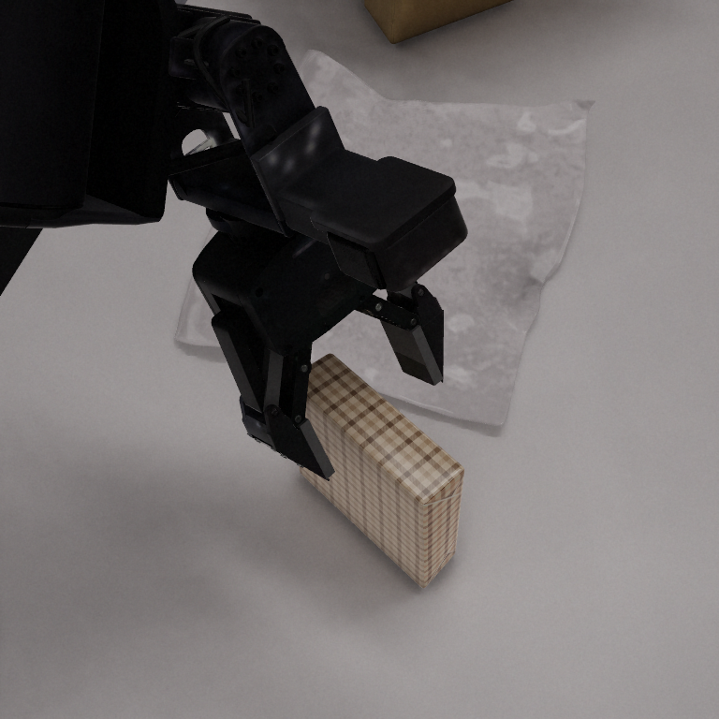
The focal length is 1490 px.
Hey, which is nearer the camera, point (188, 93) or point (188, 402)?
Looking at point (188, 93) and point (188, 402), the camera sits closer to point (188, 93).
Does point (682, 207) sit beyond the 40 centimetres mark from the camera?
Yes
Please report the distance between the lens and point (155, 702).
Point (155, 702) lies at roughly 79.9 centimetres from the camera.
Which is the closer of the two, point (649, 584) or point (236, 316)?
Out of point (649, 584) and point (236, 316), closest to the camera is point (236, 316).
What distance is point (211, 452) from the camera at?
The image puts point (211, 452) at a depth of 87.9 centimetres.
